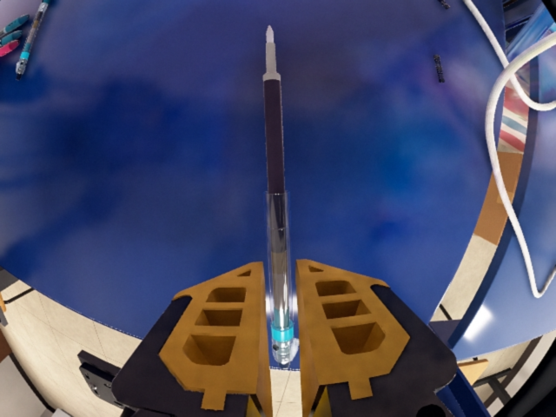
Camera-to-clear pen located at x=273, y=120 range? Give it in cm. Round it. Digits only.
8
Can you tell how far the white cable located at x=496, y=92 is from the camera? Give it in cm. Round it. Digits only.
10
camera to the surface at x=312, y=155 distance pls
Give it in cm. Round it. Digits only.
14
If I'm looking through this camera, how far away is the surface at x=499, y=249? Give it in cm. Round it. Digits only.
16
